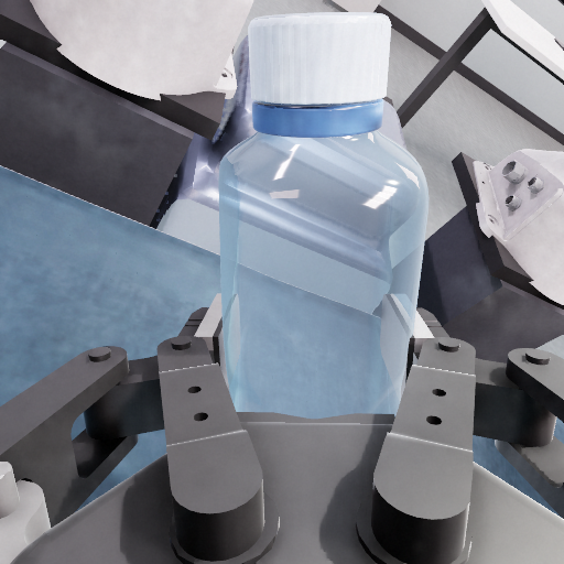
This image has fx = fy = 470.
Going by depth from the camera, is the point at 105,405 the nearer one relative to the point at 272,437? (yes/no)
Answer:
no
In this image, which is closer: the point at 297,95 or the point at 102,144?
Answer:
Should be the point at 297,95.
So how far away from us is the point at 484,378 in this picture?
Answer:
About 108 millimeters from the camera.
Depth estimate for the point at 56,394, please.
Answer:
Depth: 96 millimeters.
So how far away from us is the point at 279,117 in this picture?
Answer:
Looks like 103 millimeters.
Tell me how far it is between the point at 484,378 and the point at 102,144.
Answer:
Approximately 357 millimeters.
